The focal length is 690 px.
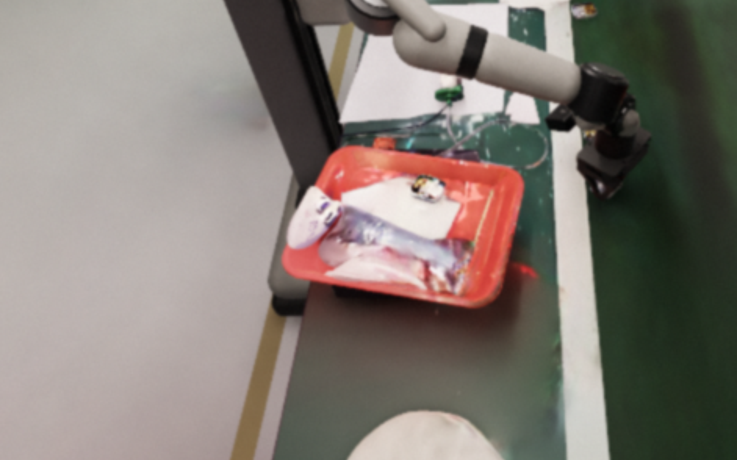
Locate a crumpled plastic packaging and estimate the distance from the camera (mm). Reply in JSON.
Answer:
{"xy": [351, 240], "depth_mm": 947}

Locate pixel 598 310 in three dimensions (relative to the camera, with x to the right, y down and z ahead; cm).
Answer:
(30.9, 10.8, 90.8)

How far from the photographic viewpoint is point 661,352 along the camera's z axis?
85.8cm

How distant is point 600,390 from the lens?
0.845 meters

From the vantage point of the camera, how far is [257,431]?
1718mm

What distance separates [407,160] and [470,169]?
92 mm

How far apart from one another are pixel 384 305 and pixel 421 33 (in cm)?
38.5

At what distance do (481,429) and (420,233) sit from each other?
25.7cm

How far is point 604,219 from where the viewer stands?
983mm

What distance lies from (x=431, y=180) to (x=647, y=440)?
17.14 inches

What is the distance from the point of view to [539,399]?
2.810 feet

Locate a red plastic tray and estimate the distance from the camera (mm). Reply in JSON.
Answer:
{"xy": [503, 213], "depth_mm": 925}

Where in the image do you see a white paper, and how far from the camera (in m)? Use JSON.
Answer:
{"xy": [412, 213], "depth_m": 0.965}

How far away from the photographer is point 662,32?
118.4 centimetres

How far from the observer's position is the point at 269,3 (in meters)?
1.237

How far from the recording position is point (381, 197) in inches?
38.97

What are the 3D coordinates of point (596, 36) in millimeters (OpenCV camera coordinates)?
(422, -357, 1206)
